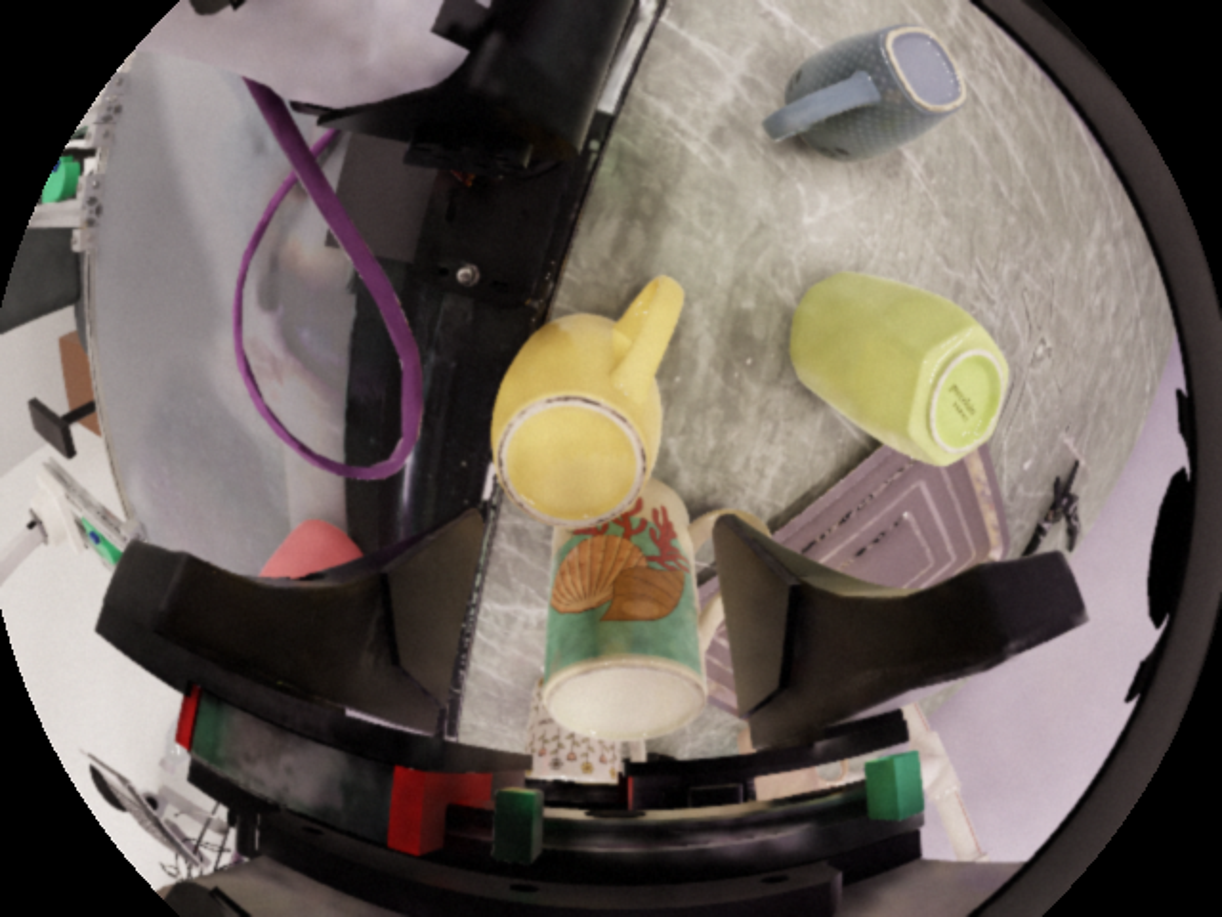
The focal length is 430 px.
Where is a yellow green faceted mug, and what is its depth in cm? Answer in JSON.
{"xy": [913, 363], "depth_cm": 13.5}
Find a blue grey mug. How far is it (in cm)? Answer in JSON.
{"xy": [867, 90], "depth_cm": 11.1}
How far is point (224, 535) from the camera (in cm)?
32.2
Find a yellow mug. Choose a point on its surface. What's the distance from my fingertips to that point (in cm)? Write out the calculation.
Where the fingertips would meet: pixel (595, 507), depth ≈ 14.3 cm
Yellow mug: pixel (550, 428), depth ≈ 15.2 cm
Ahead = object depth − fingertip depth = 15.2 − 14.3 = 0.9 cm
Right of the fingertips ≈ -1.6 cm
Down from the fingertips ≈ -2.7 cm
Total distance = √(ahead² + right² + down²) = √(0.9² + (-1.6)² + (-2.7)²) = 3.3 cm
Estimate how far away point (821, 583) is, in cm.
8.0
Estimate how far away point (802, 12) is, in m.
0.138
